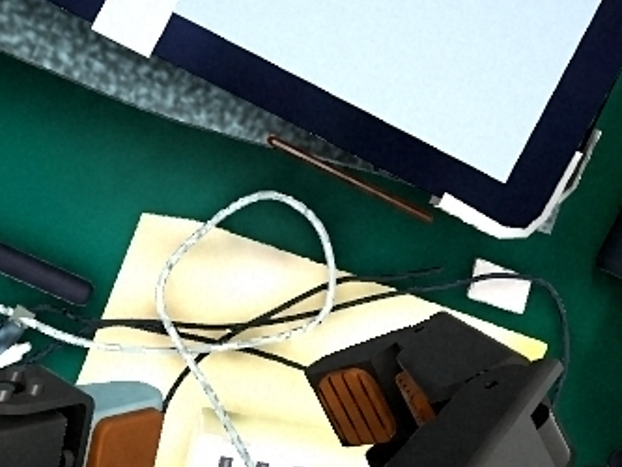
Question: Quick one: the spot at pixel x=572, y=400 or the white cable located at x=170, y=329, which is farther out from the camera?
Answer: spot at pixel x=572, y=400

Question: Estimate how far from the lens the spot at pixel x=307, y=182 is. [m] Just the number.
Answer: 0.305

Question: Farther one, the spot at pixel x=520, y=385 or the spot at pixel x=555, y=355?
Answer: spot at pixel x=555, y=355

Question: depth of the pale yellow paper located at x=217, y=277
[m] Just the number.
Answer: 0.304

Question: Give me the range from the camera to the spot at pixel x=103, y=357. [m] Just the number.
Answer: 0.302

